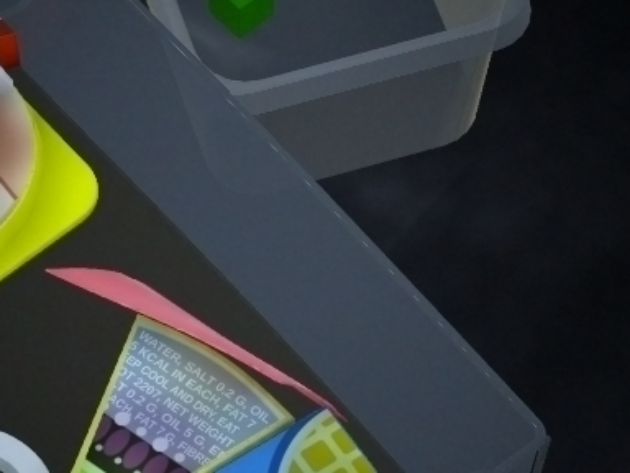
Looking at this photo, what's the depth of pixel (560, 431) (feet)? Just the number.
6.1

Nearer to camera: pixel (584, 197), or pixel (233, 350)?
pixel (233, 350)

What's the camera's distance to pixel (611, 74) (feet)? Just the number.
6.6

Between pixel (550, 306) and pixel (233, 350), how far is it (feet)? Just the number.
3.6

